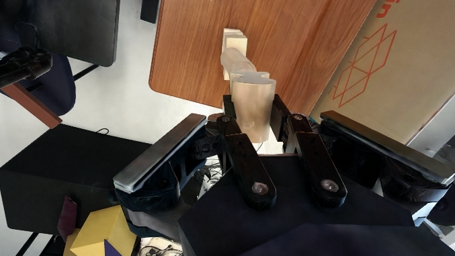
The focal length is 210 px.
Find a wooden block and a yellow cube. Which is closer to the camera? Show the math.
Wooden block: at (229, 40), depth ≈ 28.7 cm
Yellow cube: at (108, 238), depth ≈ 91.5 cm
Compare the depths: 28.7 < 91.5
Closer: wooden block
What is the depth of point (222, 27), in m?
0.36
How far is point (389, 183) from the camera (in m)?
0.09
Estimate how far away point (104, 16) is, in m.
0.38
